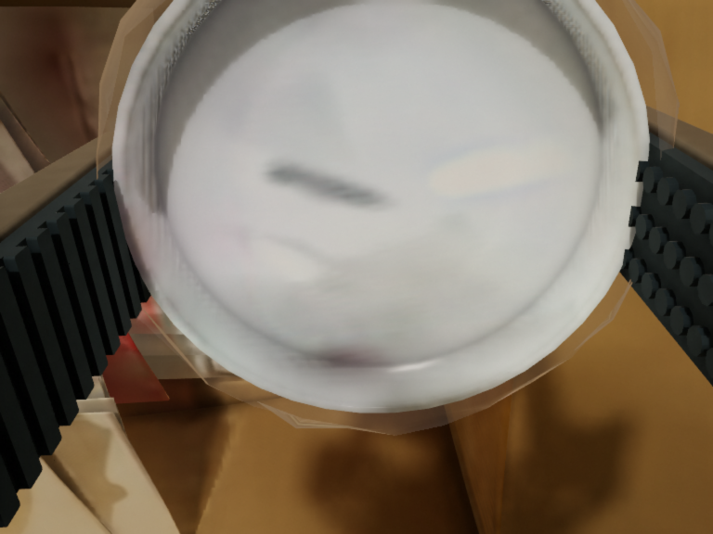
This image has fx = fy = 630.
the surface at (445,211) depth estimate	0.09m
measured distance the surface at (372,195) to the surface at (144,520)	0.25m
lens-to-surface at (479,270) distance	0.09m
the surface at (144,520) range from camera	0.28m
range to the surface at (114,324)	0.08m
